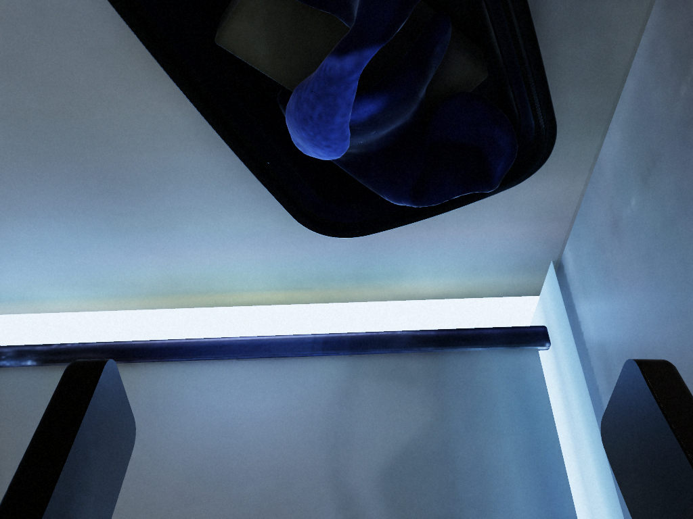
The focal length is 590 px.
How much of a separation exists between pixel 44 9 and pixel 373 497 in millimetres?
339

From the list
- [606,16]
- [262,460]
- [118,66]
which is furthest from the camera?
[262,460]

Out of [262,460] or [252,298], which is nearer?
[262,460]

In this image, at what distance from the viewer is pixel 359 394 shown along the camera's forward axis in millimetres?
433

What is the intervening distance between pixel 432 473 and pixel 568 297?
6.22 inches

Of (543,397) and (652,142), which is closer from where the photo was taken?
(652,142)

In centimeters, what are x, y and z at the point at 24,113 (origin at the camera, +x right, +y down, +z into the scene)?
(-18.2, -8.2, 33.2)

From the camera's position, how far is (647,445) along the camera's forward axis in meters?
0.09

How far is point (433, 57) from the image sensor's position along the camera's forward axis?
0.25m

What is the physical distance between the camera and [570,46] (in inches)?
11.85

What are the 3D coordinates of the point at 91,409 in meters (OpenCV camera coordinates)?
(-0.039, 0.023, 0.090)

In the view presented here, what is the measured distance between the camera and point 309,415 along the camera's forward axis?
1.395 feet

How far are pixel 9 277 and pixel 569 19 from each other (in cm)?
42.3

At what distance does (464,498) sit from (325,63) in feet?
0.99

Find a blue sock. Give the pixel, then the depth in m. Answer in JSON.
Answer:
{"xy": [324, 107], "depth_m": 0.206}

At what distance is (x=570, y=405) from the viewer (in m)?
0.41

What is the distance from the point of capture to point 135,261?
436mm

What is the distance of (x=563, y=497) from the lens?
0.38 meters
